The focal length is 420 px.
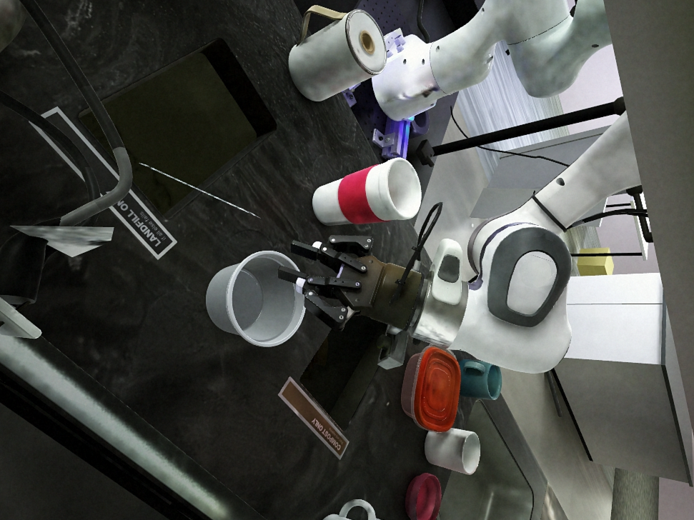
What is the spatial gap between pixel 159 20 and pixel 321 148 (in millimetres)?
292

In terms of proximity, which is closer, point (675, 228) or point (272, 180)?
point (675, 228)

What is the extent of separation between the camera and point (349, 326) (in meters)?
1.06

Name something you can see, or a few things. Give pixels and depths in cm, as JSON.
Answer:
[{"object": "white mug", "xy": [465, 447], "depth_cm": 89.3}, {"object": "translucent plastic tub", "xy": [236, 298], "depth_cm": 57.2}, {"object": "white canister", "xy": [336, 63], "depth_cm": 61.9}, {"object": "white travel cup", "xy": [383, 193], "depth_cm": 58.2}]

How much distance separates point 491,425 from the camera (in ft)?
3.74

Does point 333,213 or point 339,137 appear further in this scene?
point 339,137

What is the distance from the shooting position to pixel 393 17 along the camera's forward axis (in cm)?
111.0

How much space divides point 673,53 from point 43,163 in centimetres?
52.6

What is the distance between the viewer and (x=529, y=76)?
0.78 metres

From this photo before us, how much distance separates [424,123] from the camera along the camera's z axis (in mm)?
1128

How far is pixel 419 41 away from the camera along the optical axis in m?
0.94

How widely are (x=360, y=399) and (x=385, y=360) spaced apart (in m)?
0.22

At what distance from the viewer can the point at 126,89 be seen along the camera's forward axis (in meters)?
0.52

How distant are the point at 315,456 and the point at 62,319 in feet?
1.34

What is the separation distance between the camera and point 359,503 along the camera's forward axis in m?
0.65

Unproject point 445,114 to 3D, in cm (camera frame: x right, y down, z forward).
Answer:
(31.1, -45.8, 132.6)

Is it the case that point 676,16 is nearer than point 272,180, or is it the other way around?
point 676,16

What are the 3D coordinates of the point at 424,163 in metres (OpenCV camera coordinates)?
(0.213, -0.264, 1.159)
